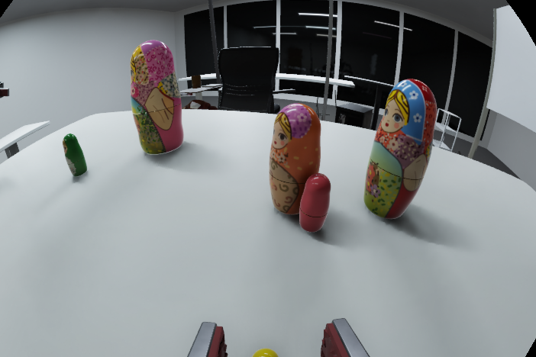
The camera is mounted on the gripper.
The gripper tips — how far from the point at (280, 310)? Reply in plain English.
The gap is 52 mm.

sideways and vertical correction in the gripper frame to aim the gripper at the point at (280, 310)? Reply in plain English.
To line the gripper up with the point at (280, 310) in its own frame, it should move 7 mm to the right and 19 mm down.

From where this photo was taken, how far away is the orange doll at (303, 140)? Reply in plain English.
I'd estimate 145 mm.

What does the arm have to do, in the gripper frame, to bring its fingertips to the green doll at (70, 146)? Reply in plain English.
In the gripper's own frame, the offset from the fingertips to the green doll at (70, 146) is 280 mm to the left, 108 mm up and 168 mm forward.

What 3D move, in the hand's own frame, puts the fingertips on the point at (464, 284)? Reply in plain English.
The TCP reaches the point at (464, 284) after a tool-frame translation of 161 mm to the right, 24 mm down and 41 mm forward.

